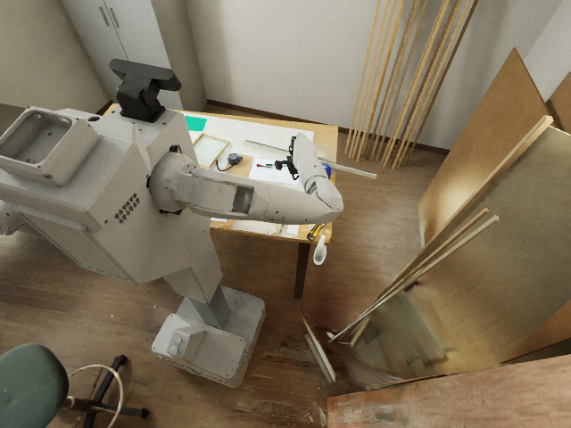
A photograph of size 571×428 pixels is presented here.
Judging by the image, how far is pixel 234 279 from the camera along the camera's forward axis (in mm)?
2218

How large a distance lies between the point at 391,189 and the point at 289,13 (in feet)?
5.70

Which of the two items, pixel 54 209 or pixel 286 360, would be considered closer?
pixel 54 209

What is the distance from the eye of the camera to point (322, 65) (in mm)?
2728

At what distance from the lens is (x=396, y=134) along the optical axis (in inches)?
104.69

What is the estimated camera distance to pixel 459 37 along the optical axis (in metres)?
2.13

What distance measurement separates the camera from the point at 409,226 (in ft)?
8.28

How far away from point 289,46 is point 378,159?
134.5cm

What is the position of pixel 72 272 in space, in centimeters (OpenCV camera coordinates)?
(-158.9, 43.6, 223.3)

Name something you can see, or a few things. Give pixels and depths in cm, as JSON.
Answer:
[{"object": "stool", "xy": [35, 394], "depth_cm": 117.0}, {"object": "long thin straight strip", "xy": [365, 172], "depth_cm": 163.9}]

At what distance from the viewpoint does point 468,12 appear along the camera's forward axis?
2.11m

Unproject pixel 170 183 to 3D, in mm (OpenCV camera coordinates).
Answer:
(-275, -74, 717)

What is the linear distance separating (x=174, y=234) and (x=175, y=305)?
4.632ft

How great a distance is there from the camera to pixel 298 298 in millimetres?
2124

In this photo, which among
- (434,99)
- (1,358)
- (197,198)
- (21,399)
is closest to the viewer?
(197,198)

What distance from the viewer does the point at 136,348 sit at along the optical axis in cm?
193.1

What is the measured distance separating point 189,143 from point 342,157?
2349 mm

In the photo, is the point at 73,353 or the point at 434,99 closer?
the point at 73,353
